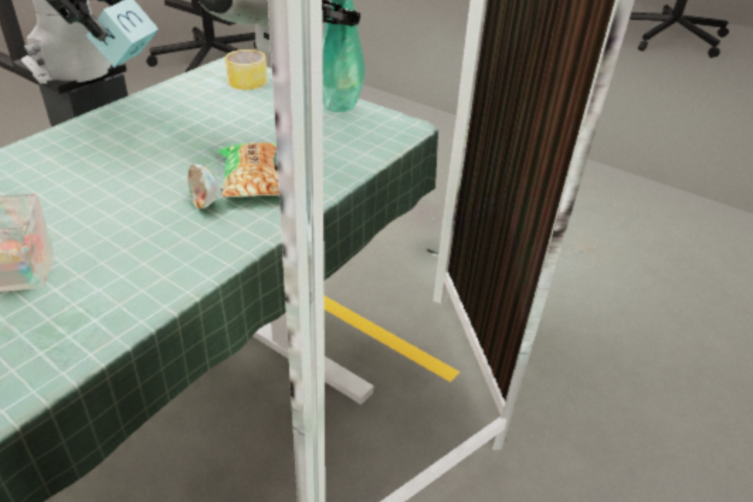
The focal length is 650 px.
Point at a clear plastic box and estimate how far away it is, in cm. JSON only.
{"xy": [26, 243], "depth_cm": 85.7}
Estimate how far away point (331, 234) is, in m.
1.10
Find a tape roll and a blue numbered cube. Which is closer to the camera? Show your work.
Tape roll: at (241, 67), depth ~ 138.8 cm
Blue numbered cube: at (126, 29), depth ~ 103.4 cm
Depths: 103.4 < 138.8
Closer: blue numbered cube
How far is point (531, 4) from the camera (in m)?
1.23
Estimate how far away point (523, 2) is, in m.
1.26
